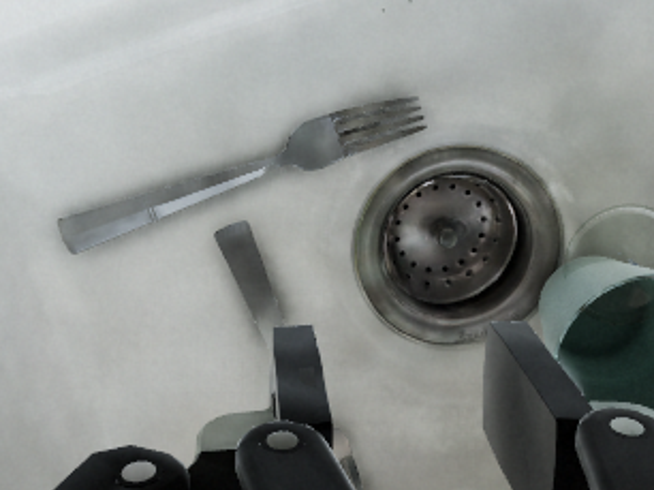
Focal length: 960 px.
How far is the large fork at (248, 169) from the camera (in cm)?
51.1
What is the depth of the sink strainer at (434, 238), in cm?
55.5
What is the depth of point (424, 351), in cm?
54.7
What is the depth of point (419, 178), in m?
0.53
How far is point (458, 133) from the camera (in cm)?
52.0
